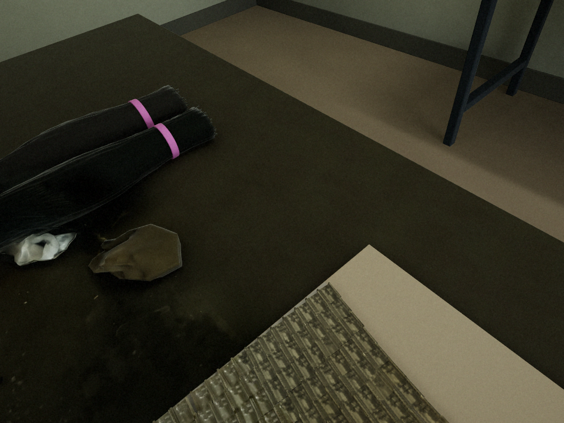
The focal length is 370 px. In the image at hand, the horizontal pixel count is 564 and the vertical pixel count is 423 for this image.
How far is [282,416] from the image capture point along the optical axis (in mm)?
258

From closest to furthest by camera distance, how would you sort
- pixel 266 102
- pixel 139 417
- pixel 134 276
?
pixel 139 417 → pixel 134 276 → pixel 266 102

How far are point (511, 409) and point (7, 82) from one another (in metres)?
0.950

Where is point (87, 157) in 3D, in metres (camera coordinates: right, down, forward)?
(-0.235, -0.065, 0.446)

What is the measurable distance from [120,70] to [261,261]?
1.857 ft

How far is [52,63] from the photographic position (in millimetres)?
789

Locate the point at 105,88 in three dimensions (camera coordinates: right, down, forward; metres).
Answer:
(-0.328, -0.229, 0.685)

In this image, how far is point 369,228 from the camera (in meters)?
0.401

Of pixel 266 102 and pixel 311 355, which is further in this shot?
pixel 266 102

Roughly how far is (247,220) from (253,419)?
0.216 m

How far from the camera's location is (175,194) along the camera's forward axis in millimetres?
468

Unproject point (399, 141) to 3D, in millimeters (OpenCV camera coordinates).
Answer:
(562, -336, 1765)

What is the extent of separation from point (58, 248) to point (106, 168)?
0.104 meters

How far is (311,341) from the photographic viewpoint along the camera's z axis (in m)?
0.295

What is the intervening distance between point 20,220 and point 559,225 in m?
1.605

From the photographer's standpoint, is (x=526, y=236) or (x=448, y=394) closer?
(x=448, y=394)

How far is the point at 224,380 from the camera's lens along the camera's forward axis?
0.912ft

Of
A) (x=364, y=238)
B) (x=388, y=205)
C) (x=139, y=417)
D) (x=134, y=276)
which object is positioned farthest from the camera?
(x=388, y=205)

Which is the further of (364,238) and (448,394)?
(364,238)

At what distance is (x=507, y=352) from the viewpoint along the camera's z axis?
27.6cm

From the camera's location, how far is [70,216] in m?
0.429

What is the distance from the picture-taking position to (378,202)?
425 mm

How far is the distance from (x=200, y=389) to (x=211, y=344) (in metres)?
0.053
